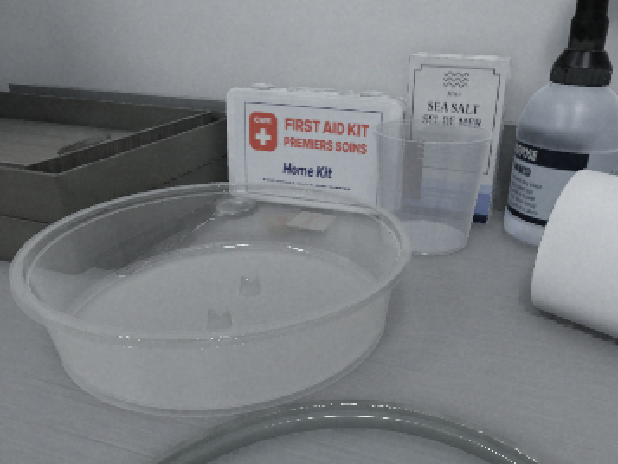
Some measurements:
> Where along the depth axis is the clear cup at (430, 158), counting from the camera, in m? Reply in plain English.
Approximately 0.442m.
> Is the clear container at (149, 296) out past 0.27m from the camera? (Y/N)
Y
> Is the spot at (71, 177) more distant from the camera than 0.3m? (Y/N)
Y
